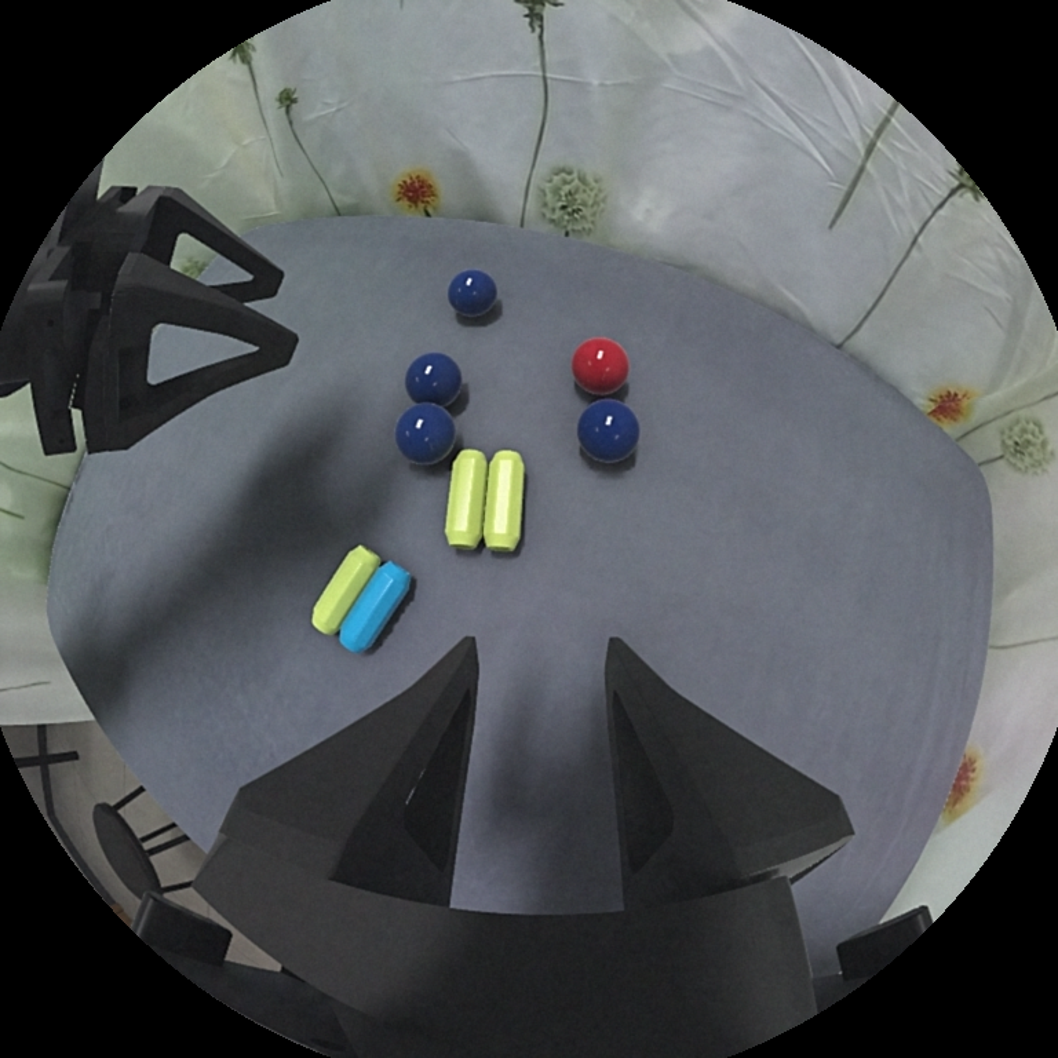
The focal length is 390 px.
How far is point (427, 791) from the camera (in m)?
0.077
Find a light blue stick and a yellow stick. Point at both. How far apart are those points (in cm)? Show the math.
Light blue stick: pixel (365, 621), depth ≈ 18.1 cm
Yellow stick: pixel (466, 466), depth ≈ 19.8 cm
Gap in the image plane ≈ 9.4 cm
Depth gap = 19.8 - 18.1 = 1.7 cm
Straight-line distance = √(gap in the image plane² + depth gap²) = √(9.4² + 1.7²) = 9.6 cm
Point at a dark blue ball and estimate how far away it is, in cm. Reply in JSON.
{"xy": [469, 295], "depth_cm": 21.8}
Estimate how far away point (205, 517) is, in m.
0.218
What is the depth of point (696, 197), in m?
0.213
